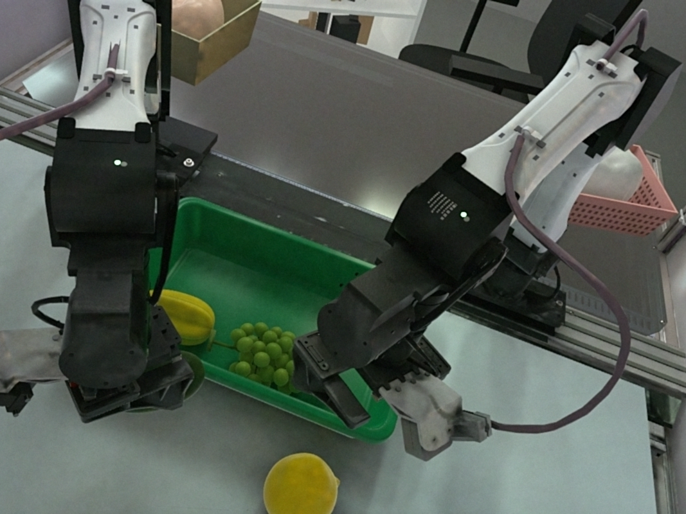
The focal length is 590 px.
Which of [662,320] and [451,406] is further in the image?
[662,320]

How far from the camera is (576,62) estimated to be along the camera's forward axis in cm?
51.4

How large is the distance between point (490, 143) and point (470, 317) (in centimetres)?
45.6

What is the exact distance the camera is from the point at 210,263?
33.36 inches

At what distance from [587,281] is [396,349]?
0.599 ft

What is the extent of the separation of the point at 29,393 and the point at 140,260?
15.9 cm

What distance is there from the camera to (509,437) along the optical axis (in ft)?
2.526

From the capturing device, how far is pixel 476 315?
0.888m

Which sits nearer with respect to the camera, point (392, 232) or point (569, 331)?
point (392, 232)

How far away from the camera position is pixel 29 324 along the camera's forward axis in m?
0.722

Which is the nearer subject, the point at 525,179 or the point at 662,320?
the point at 525,179

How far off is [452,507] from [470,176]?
0.418 m

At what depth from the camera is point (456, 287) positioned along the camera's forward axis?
0.476 m

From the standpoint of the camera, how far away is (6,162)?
2.944ft

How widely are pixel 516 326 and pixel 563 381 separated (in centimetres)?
10.0

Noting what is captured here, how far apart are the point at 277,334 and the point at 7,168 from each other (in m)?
0.516

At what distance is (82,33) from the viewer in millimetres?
523

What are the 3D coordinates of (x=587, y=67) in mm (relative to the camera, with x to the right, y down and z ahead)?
(206, -160, 509)

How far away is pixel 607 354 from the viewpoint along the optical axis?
0.900 meters

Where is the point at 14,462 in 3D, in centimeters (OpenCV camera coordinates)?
(-34.8, 21.8, 61.1)

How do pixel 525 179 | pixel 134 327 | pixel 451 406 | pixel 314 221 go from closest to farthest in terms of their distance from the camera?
pixel 134 327
pixel 525 179
pixel 451 406
pixel 314 221

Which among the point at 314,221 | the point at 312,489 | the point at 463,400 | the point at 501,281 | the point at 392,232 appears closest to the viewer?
the point at 392,232

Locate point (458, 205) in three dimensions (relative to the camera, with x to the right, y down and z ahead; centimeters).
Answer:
(8.8, -3.9, 45.6)
